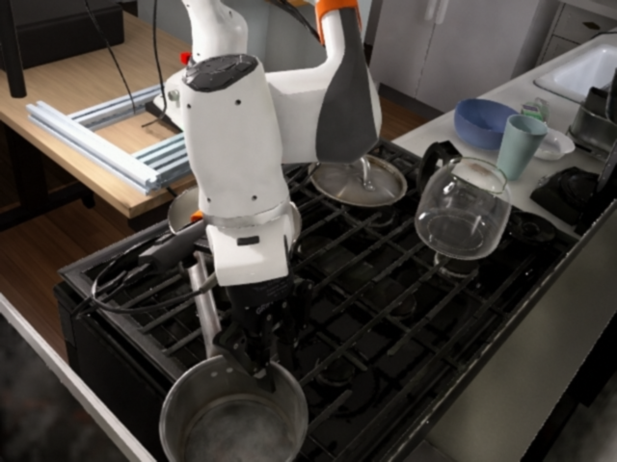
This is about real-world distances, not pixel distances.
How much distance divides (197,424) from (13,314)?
31.4 cm

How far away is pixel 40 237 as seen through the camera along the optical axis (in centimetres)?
227.3

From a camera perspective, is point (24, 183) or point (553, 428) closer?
point (553, 428)

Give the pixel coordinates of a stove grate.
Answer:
[398,398]

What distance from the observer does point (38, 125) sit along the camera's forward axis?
1257mm

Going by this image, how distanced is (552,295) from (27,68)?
4.513 feet

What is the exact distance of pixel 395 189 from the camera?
3.733 ft

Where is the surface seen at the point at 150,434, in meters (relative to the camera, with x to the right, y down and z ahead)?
(-0.229, 0.296, 0.845)

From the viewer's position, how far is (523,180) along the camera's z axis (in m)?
1.311

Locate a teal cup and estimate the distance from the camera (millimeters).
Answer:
(515, 148), 1242 millimeters

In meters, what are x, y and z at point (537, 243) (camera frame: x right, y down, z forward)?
(0.414, 0.024, 1.051)

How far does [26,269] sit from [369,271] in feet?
5.272

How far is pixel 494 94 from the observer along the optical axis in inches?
65.90

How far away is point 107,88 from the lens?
4.732 ft

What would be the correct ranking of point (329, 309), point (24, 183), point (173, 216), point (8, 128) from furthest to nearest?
point (24, 183) → point (8, 128) → point (329, 309) → point (173, 216)

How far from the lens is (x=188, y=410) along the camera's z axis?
0.670 meters

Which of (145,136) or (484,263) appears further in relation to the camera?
(145,136)

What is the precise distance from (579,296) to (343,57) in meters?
0.336

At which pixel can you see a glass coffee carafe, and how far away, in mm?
[462, 217], 937 mm

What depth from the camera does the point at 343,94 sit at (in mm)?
550
